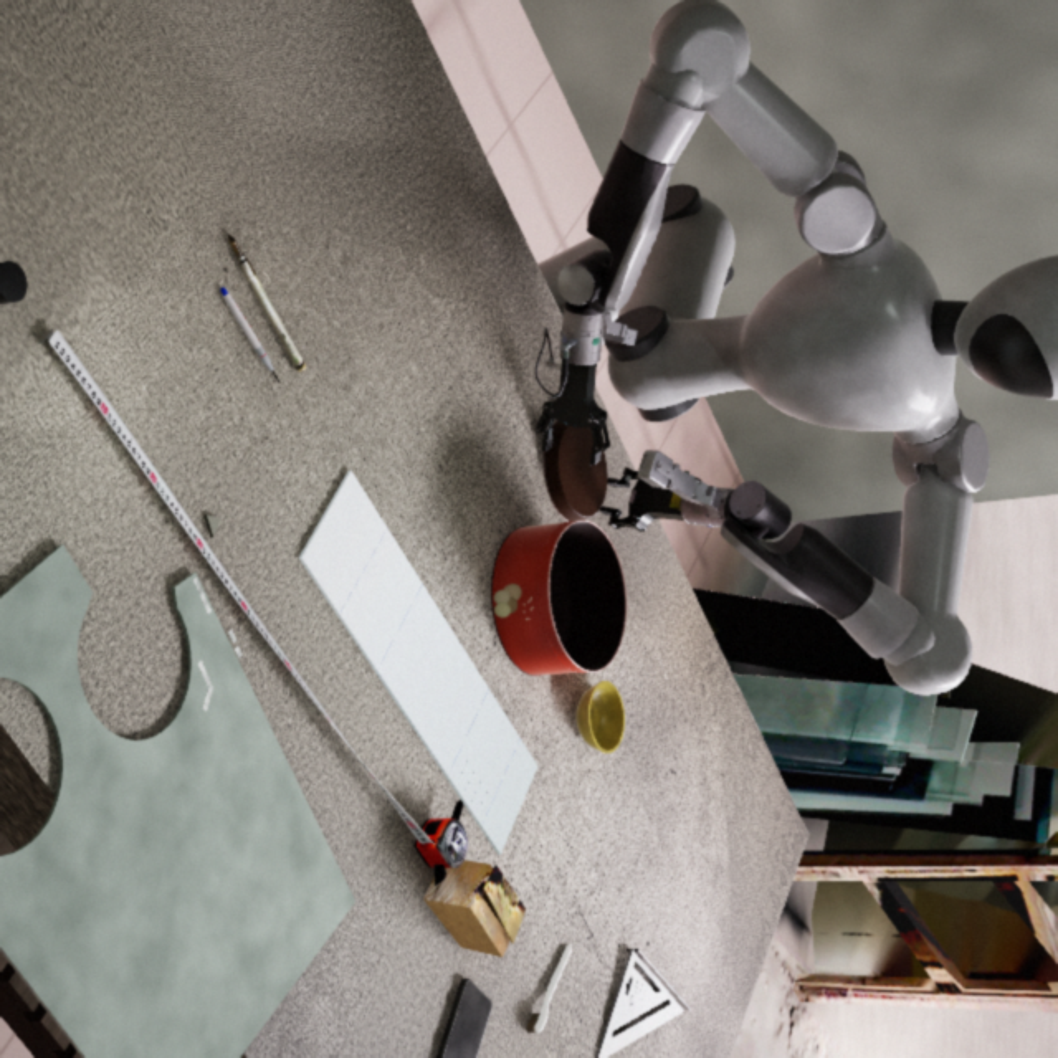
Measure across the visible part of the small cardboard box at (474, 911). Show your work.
True size ≈ 10.0 cm
Endpoints: (448, 932), (509, 884)
Apparent size = √((509 − 448)² + (932 − 884)²) = 78 px
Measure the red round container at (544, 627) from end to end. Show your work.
True size ≈ 20.2 cm
Endpoints: (554, 524), (563, 672)
Apparent size = √((563 − 554)² + (672 − 524)²) = 148 px
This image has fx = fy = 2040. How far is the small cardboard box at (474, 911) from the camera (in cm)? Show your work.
Distance = focal length × true size ÷ apparent size = 2040 × 10.0 ÷ 78 = 261.5 cm
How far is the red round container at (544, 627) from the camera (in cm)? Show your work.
Distance = focal length × true size ÷ apparent size = 2040 × 20.2 ÷ 148 = 278.4 cm
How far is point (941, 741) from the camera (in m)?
4.509
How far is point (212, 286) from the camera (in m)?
2.340
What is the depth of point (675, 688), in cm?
319.8
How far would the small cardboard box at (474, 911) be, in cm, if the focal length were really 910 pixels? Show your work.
Distance = focal length × true size ÷ apparent size = 910 × 10.0 ÷ 78 = 116.7 cm
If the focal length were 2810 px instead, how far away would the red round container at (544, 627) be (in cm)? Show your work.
Distance = focal length × true size ÷ apparent size = 2810 × 20.2 ÷ 148 = 383.5 cm
